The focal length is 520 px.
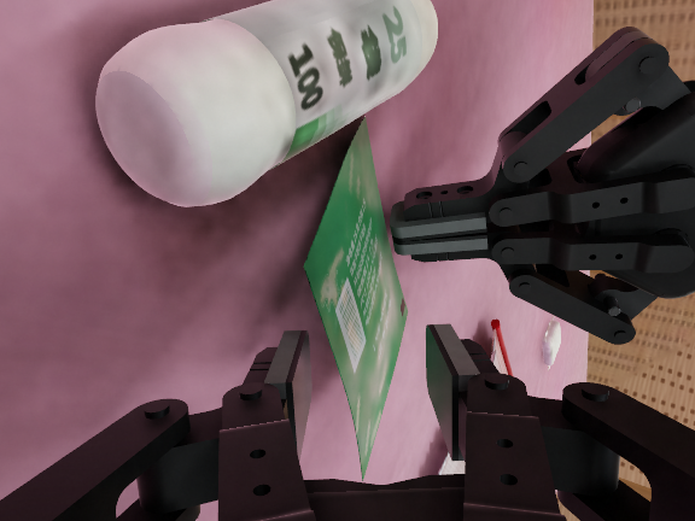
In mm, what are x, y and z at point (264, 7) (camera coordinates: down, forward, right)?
(-58, 118, -19)

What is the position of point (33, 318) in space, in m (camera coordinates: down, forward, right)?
(0.012, 0.110, -0.066)

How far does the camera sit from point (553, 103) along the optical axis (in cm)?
17.9

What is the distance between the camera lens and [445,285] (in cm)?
29.3

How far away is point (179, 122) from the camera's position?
0.10 metres

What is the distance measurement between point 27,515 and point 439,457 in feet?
0.97

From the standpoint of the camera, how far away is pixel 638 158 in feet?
0.57

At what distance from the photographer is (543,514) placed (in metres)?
0.06

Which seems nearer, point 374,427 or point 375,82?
point 375,82

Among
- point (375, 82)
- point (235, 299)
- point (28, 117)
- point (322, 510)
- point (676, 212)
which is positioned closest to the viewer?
point (322, 510)

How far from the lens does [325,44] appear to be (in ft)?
0.39

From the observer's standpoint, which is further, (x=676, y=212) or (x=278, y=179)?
(x=676, y=212)

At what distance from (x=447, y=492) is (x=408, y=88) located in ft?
0.58

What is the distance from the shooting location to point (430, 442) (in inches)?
12.57

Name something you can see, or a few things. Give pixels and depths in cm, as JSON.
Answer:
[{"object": "green flat packet", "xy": [360, 275], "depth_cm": 17.0}]

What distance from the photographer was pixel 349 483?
0.09m

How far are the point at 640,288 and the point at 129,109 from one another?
0.648 ft
